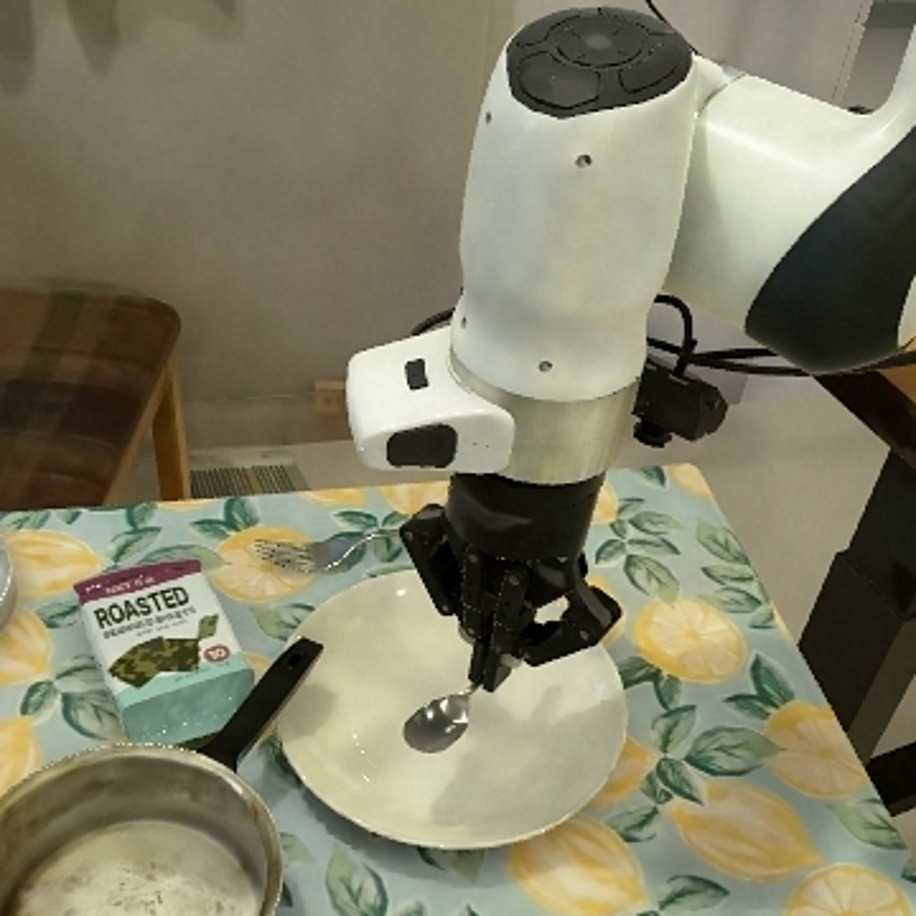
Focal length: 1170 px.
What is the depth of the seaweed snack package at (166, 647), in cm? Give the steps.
Real size ≈ 8.2 cm
Endpoints: (101, 674), (229, 623)
Apparent size = √((229 - 101)² + (674 - 623)²) = 138 px
Distance = focal length × real size / apparent size = 1170 × 8.2 / 138 = 69.5 cm
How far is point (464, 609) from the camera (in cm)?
65.1
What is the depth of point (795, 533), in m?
2.042
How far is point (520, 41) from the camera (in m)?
0.435
